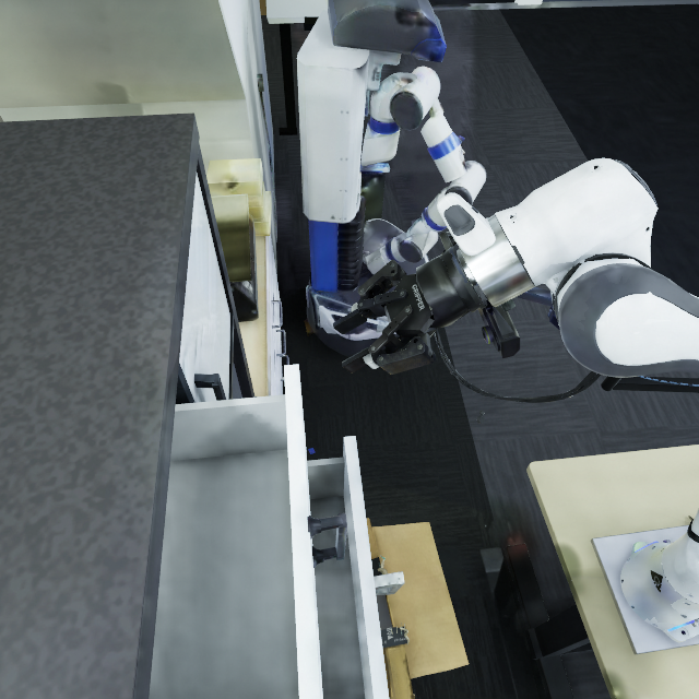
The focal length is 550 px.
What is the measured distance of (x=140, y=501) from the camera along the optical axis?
1.376 feet

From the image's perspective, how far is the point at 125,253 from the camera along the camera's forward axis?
1.892ft

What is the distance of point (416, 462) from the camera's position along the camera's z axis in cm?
218.5

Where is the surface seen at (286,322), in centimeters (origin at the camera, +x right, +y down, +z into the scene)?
(-29.7, -12.7, 259.6)

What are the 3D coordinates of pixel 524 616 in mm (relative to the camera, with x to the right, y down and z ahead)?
(564, 859, 1767)

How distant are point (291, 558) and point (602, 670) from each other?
82.7 cm

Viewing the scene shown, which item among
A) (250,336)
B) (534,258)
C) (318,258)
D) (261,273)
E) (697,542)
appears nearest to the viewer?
(534,258)

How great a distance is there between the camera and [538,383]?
2.415m

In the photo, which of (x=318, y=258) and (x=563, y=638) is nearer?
(x=563, y=638)

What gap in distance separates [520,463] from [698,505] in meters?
0.968

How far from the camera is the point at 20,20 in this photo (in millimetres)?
1177

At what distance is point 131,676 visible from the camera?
1.153 ft

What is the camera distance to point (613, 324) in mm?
458

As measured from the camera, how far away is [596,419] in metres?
2.313

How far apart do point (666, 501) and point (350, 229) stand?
4.107 feet

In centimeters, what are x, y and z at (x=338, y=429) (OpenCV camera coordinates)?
(-4.7, 33.1, 226.5)

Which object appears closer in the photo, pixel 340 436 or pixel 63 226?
pixel 63 226

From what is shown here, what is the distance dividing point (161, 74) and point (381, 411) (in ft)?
4.787

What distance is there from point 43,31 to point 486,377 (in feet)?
6.408

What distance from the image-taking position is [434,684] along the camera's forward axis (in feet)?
5.703

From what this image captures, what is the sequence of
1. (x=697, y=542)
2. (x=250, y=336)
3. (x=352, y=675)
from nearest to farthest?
(x=352, y=675), (x=697, y=542), (x=250, y=336)

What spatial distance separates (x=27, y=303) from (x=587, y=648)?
1.821m

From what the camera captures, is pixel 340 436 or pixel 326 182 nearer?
pixel 326 182
